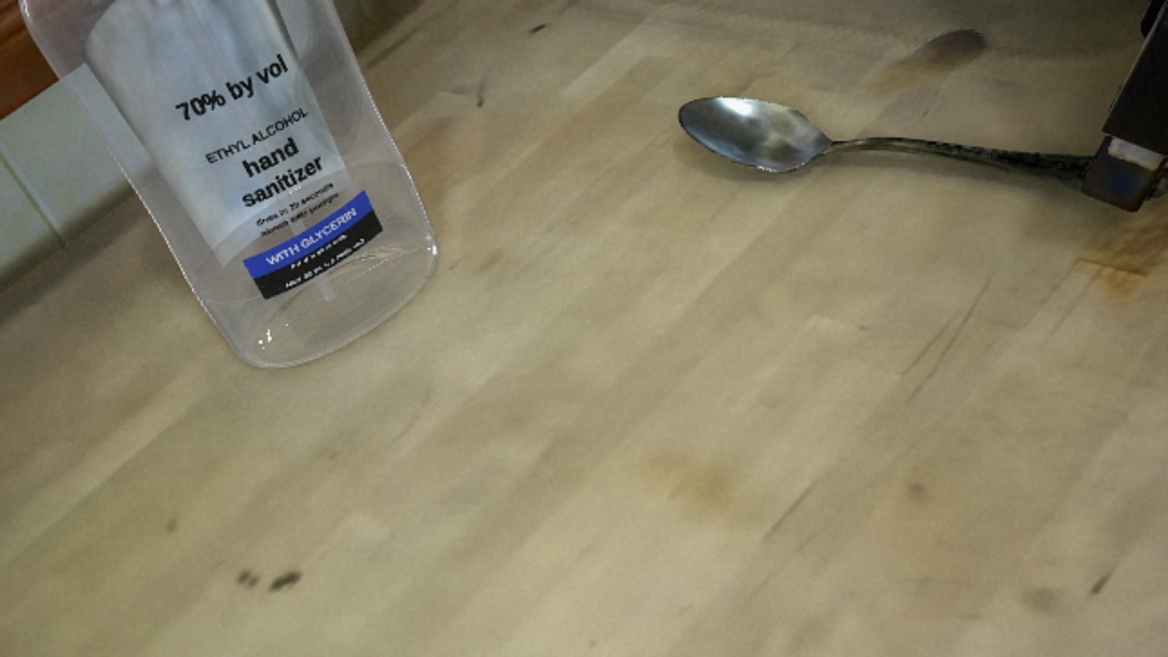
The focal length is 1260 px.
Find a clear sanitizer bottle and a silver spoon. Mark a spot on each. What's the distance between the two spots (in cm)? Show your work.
Clear sanitizer bottle: at (310, 160), depth ≈ 47.8 cm
Silver spoon: at (750, 134), depth ≈ 54.3 cm
Offset across the image ≈ 17.8 cm
Depth offset = 54.3 − 47.8 = 6.5 cm
Straight-line distance = √(offset across the image² + depth offset²) = √(17.8² + 6.5²) = 18.9 cm
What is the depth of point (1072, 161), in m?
0.469
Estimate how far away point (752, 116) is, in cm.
54.4
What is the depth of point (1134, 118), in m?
0.376
